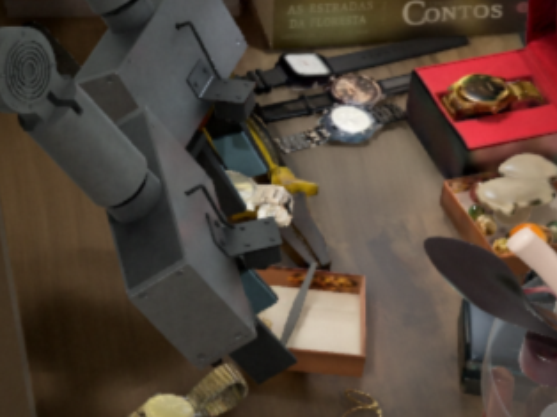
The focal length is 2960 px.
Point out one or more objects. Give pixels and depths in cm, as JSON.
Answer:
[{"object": "dark oval disc", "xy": [465, 259], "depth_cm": 177.6}, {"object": "gold watch", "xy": [490, 93], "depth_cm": 232.0}, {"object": "black square watch", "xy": [329, 68], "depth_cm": 241.2}, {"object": "steel watch", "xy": [345, 130], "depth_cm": 234.7}]

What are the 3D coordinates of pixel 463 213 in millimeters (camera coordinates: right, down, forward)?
(142, 4, 2272)

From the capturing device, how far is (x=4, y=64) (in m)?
1.725

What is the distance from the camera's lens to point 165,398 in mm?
2090

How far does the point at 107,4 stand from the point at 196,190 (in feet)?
0.956

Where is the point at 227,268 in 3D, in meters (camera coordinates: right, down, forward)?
(-0.032, 0.038, 1.848)

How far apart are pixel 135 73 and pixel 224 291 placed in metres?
0.315

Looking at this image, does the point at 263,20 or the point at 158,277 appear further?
the point at 263,20

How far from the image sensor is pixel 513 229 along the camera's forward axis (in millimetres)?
2249

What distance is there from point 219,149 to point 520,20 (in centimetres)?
38.7

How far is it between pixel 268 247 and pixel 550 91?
1.801 ft

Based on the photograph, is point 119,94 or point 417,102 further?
point 417,102

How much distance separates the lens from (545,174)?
2281 mm

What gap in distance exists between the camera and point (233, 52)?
2.189m

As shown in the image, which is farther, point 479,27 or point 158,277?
point 479,27

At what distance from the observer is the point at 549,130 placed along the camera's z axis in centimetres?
231.4

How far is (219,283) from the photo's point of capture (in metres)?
1.810

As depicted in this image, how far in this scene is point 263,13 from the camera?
2.448m
